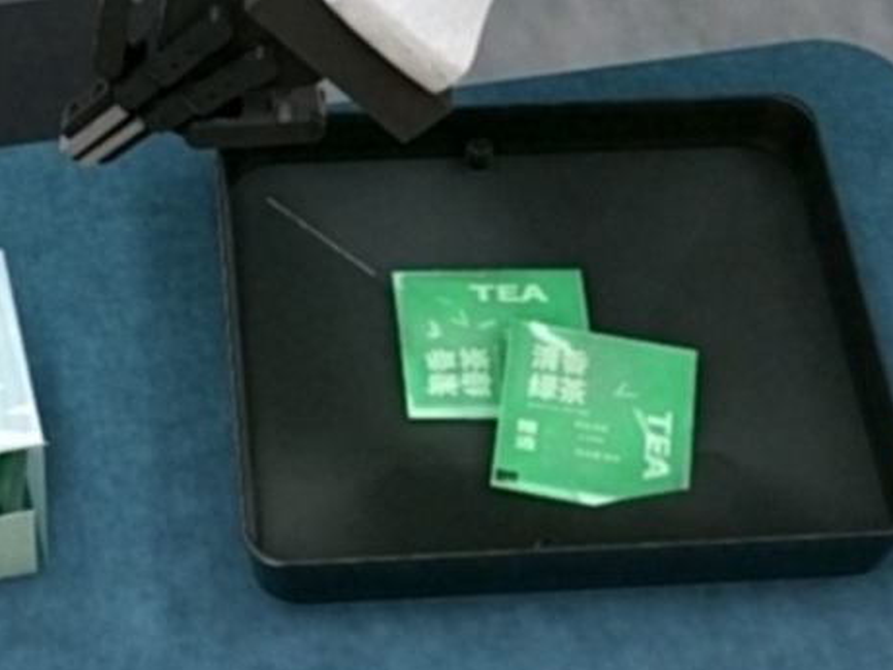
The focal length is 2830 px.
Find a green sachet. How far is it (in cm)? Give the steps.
Pixel: (635, 434)
Edges: (501, 405), (691, 429)
Apparent span = √((691 − 501)² + (429 − 405)²) = 192 px
True span ≈ 8.8 cm
Depth = focal length × true span ÷ apparent span = 2830 × 8.8 ÷ 192 = 129.7 cm
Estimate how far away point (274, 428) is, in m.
1.29
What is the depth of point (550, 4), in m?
2.56
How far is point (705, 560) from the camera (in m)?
1.23
